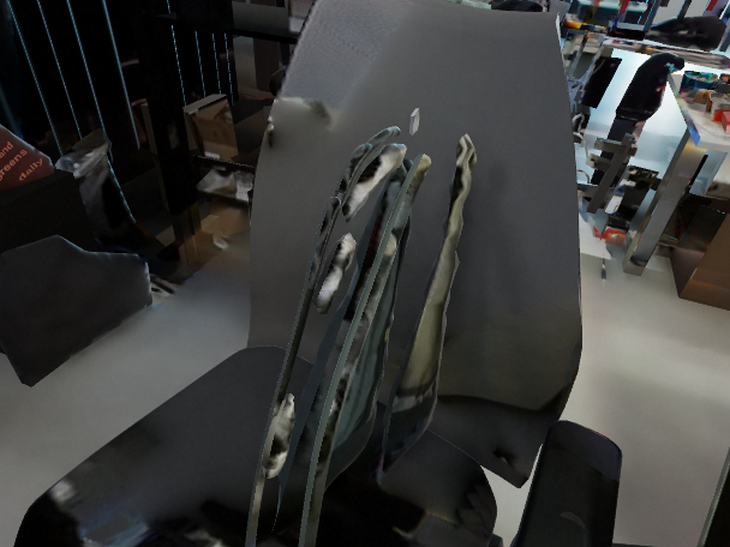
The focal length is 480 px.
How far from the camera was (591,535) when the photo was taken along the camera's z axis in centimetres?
39.6

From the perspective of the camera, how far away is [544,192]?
1.614ft

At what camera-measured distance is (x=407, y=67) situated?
0.595m

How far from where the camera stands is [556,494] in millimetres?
425

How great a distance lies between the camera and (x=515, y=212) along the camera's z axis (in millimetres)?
527

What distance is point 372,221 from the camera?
520 millimetres

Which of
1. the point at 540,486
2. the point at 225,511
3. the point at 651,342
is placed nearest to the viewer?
the point at 540,486

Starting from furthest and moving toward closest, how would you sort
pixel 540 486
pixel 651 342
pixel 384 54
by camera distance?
pixel 651 342, pixel 384 54, pixel 540 486

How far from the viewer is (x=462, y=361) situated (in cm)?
64.9

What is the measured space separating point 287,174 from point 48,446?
3.149 ft

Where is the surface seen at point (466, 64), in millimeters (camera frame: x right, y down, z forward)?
(115, -237, 553)

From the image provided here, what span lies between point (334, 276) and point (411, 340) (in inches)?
7.13

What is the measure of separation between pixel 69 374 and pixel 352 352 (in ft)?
4.027

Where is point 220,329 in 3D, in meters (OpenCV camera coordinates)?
(-0.450, 0.174, 1.494)

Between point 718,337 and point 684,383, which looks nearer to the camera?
point 684,383

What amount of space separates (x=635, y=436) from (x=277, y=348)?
1030 mm

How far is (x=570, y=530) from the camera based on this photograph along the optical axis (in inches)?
15.59

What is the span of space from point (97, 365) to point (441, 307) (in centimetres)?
117.1

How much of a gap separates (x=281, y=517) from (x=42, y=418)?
3.274 feet

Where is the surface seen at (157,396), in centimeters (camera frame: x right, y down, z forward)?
(-55.1, 32.8, 127.2)

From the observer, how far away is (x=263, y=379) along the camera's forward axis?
0.729 meters

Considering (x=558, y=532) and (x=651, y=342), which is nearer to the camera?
(x=558, y=532)

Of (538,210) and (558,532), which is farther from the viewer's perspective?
(538,210)
